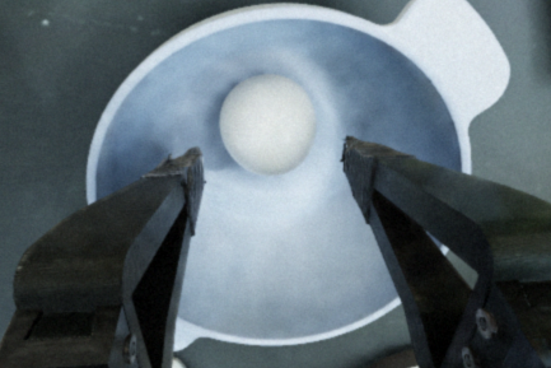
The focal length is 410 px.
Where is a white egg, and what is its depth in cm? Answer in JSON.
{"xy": [251, 117], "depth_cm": 14.5}
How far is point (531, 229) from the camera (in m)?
0.074
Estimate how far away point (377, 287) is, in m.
0.154
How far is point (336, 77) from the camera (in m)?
0.166
